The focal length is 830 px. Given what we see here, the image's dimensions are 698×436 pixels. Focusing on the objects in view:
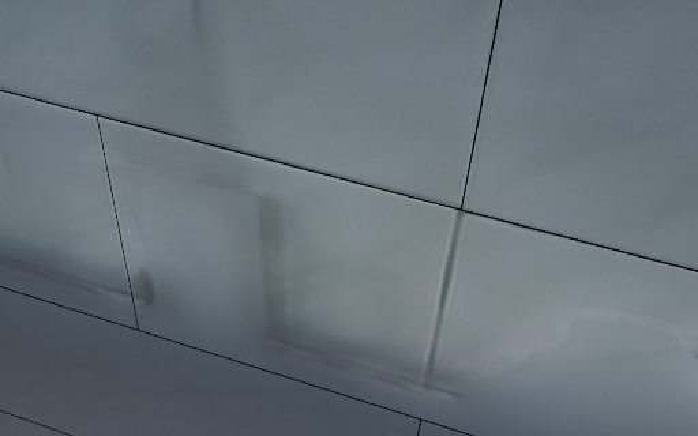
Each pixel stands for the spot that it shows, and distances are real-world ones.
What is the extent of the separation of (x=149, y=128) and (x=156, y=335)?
0.667ft

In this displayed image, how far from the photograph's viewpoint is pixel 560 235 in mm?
440

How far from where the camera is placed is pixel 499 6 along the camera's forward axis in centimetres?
36.7

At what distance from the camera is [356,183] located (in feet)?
1.518

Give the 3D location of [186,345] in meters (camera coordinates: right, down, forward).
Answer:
(-0.123, 0.096, 0.626)

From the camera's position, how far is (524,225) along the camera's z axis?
0.444 meters

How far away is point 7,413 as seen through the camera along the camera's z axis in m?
0.807

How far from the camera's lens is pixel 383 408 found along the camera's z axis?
0.595 metres

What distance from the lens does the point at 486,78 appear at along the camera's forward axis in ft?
1.289

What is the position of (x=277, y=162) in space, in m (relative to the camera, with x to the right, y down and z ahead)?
(-0.041, -0.031, 0.472)

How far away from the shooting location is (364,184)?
18.18 inches

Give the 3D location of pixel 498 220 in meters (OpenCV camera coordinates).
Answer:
(0.080, 0.001, 0.447)

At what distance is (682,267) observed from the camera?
0.427 metres
